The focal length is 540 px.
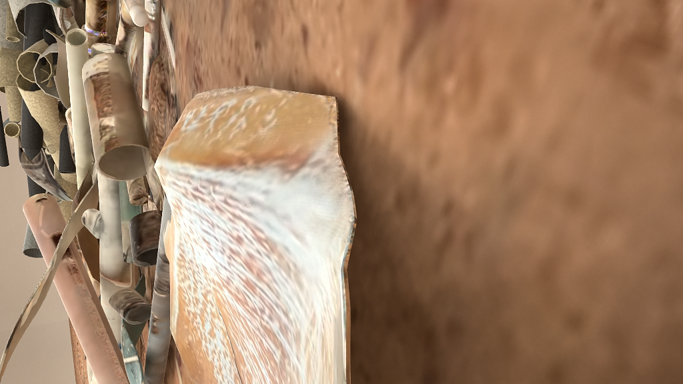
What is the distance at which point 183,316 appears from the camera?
0.342m

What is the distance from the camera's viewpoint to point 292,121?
0.645 ft

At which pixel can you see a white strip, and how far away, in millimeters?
[150, 9], 439 millimeters

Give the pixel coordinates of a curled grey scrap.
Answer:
(39,163)

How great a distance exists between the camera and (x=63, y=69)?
2.343 ft

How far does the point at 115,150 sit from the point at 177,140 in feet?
1.110

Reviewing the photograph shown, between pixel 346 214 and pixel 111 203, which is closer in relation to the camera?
pixel 346 214

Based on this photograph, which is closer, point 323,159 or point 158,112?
point 323,159

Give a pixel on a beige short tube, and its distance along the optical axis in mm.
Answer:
[107, 114], 502 mm

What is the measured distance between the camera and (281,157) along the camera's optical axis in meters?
0.188

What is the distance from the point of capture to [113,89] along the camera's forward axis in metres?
0.519

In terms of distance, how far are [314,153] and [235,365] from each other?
0.166 metres

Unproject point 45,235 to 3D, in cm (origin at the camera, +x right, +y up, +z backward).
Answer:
(-36.5, -5.4, -66.9)

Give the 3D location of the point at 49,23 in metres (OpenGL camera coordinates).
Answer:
(-0.560, 0.323, -1.041)

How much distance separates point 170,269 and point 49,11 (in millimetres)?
944

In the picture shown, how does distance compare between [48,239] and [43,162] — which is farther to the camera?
[43,162]

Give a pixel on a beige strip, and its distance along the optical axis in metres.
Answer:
[69,233], 0.627 metres

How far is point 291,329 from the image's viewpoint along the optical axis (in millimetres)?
182

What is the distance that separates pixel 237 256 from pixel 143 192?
38.7 cm

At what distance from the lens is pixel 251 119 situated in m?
0.210

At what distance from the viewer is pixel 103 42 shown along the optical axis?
24.22 inches
